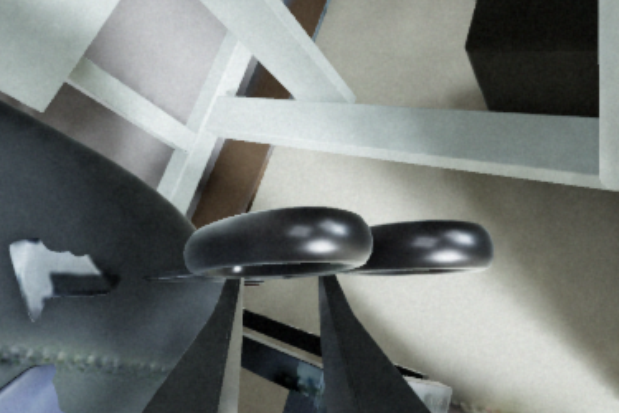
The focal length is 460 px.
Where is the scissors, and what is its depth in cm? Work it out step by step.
Pixel: (418, 250)
Opposite edges: (183, 252), (488, 232)
Size in the image = sqrt((488 - 183)**2 + (252 - 232)**2) = 306 px
Real size ~ 5.9 cm
Distance = focal length * real size / size in the image = 460 * 5.9 / 306 = 8.9 cm
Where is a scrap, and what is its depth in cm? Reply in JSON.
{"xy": [63, 280], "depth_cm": 22.8}
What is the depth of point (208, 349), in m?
0.126
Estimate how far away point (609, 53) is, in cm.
27.8
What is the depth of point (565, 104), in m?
0.551
